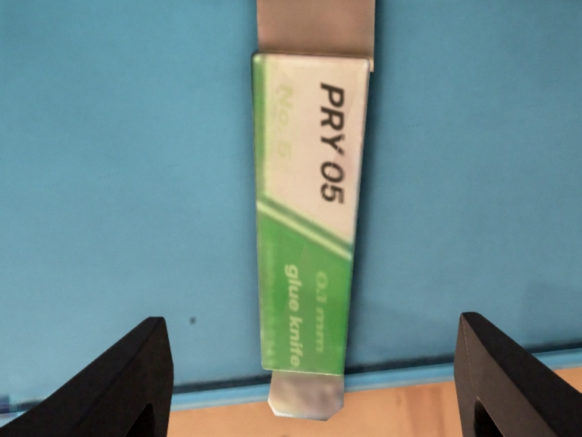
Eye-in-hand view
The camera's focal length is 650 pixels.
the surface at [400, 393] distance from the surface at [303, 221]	6.6 centimeters
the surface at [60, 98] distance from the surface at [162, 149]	2.3 centimeters
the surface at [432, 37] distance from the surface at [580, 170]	4.4 centimeters
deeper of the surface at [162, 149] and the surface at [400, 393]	the surface at [400, 393]
